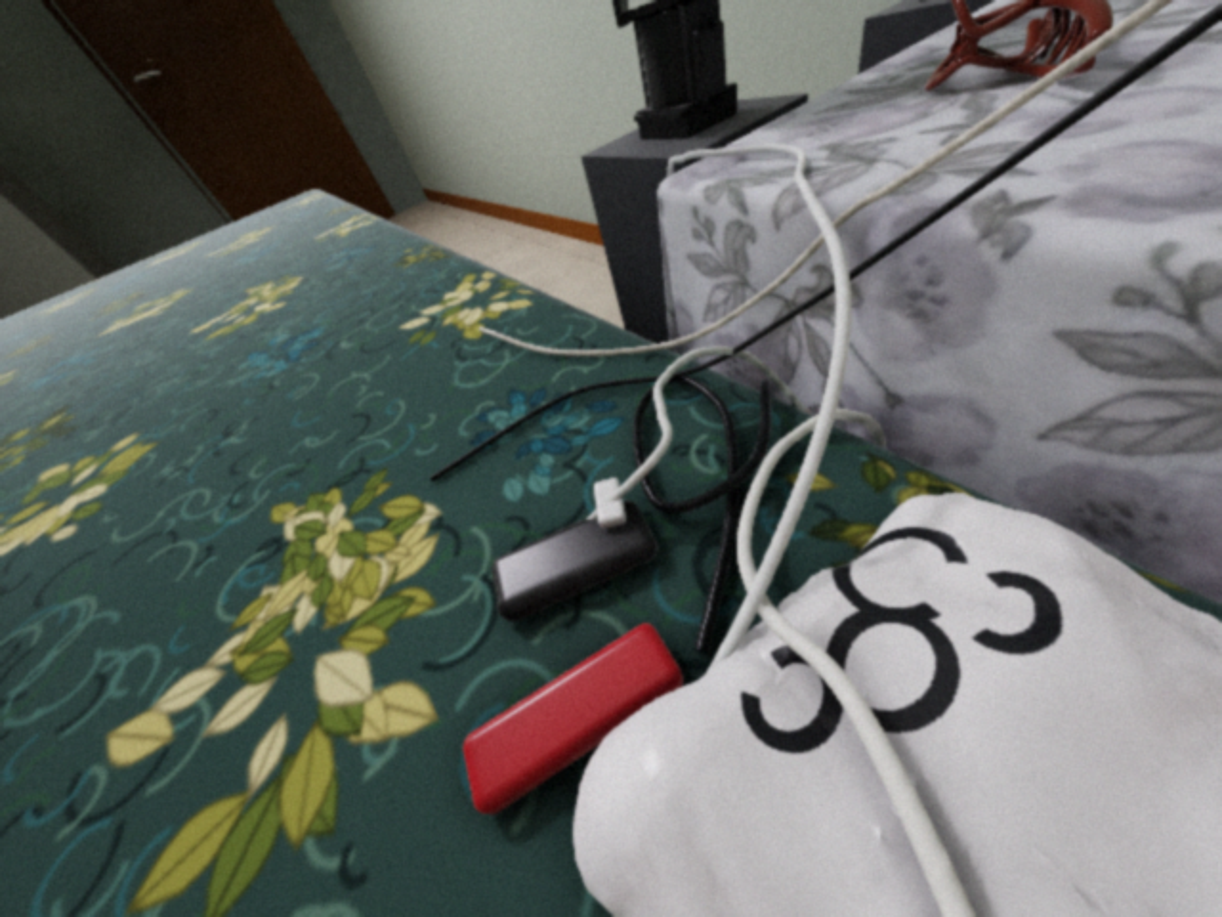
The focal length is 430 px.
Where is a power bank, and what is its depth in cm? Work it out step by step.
Pixel: (619, 551)
Endpoints: (496, 593), (649, 526)
Size in pixels = √((649 − 496)² + (593 − 526)²) = 167 px
Actual size ≈ 6.4 cm
Distance = focal length × actual size ÷ size in pixels = 430 × 6.4 ÷ 167 = 16.5 cm
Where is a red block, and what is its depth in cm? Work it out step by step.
Pixel: (610, 698)
Endpoints: (470, 782), (668, 650)
Size in pixels = √((668 − 470)² + (782 − 650)²) = 238 px
Actual size ≈ 6.8 cm
Distance = focal length × actual size ÷ size in pixels = 430 × 6.8 ÷ 238 = 12.3 cm
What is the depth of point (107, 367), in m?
0.551
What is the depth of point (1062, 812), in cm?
7.9
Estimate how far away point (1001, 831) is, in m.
0.078
